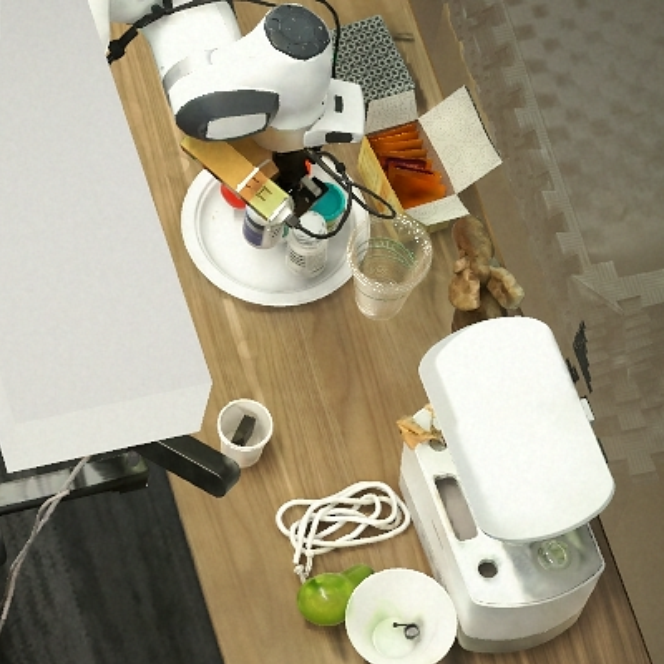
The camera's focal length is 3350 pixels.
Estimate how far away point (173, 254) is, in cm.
389.2
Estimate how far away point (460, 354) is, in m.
3.503
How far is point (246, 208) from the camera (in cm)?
375.5
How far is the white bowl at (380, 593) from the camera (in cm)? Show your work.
Physical size ≈ 12.1 cm
Opposite edges: (345, 620), (456, 620)
Size in the image = 456 - 345 = 111 px
Distance = focal length × physical size / size in the image = 3350 × 12.1 / 111 = 365.2 cm
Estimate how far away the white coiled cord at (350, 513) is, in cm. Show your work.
Physical size ≈ 13.1 cm
Opposite edges: (292, 544), (393, 491)
Size in the image = √((393 - 292)² + (544 - 491)²) = 114 px
Distance = focal length × physical size / size in the image = 3350 × 13.1 / 114 = 385.0 cm
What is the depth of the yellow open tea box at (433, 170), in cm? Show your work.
Physical size ≈ 16.6 cm
Opposite edges: (397, 94), (455, 217)
Size in the image = √((455 - 397)² + (217 - 94)²) = 136 px
Distance = focal length × physical size / size in the image = 3350 × 16.6 / 136 = 408.9 cm
